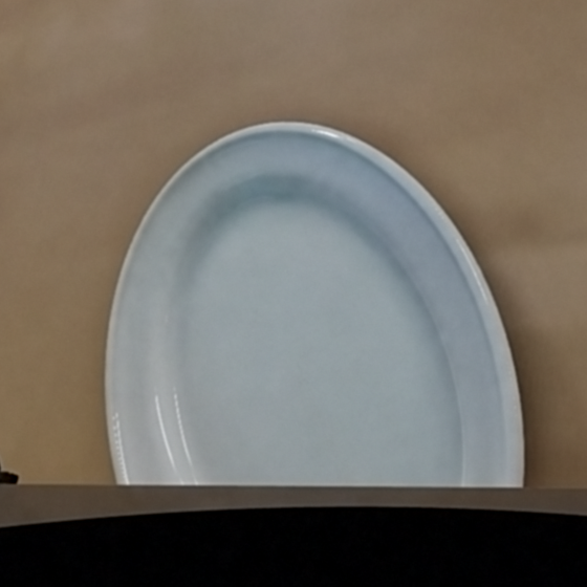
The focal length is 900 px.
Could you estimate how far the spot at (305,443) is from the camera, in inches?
approx. 9.9in
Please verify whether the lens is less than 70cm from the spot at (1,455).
yes
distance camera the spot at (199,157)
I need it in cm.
approx. 29.9cm
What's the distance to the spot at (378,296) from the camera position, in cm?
approx. 24.9cm
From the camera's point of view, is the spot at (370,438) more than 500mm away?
no
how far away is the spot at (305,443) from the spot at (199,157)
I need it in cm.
approx. 10.4cm
